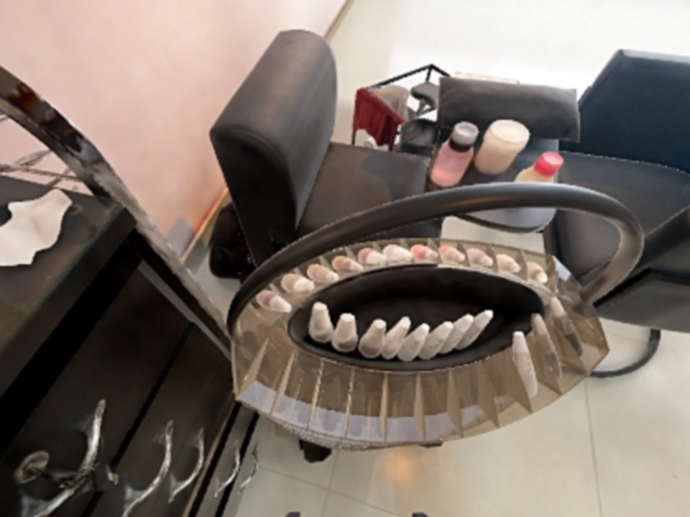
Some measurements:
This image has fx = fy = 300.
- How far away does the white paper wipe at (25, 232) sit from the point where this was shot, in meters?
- I'd say 0.213 meters.
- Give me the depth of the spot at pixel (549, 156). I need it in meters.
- The camera is 0.624 meters from the spot at pixel (549, 156).
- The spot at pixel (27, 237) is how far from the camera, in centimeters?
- I'd say 21.1 centimeters.
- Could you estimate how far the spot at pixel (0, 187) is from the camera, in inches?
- Around 9.9 inches.
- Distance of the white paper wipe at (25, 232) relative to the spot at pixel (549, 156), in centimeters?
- It's about 76.1 centimeters.
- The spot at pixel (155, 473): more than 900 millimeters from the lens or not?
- No
